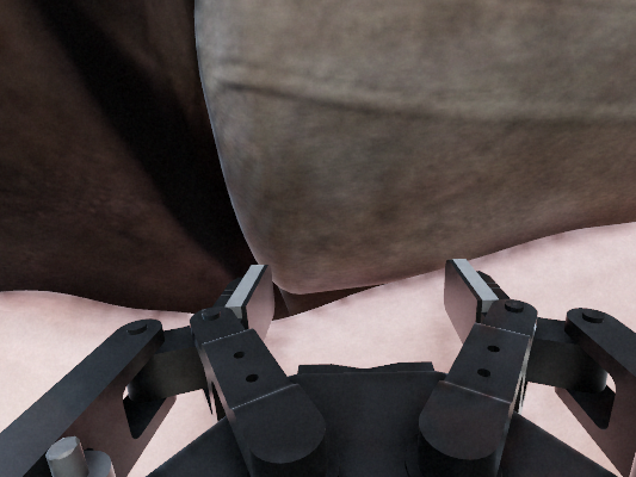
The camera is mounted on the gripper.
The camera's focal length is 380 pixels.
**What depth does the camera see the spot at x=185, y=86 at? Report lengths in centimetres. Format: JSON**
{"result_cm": 14.1}

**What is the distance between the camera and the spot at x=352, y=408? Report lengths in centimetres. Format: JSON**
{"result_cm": 7.4}

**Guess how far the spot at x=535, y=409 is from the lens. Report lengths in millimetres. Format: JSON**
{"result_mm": 167}

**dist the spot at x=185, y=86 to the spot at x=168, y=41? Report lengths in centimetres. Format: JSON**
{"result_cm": 1.6}

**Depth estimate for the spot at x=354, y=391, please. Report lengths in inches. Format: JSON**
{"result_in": 3.1}

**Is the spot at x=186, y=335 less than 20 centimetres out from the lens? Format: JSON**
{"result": true}

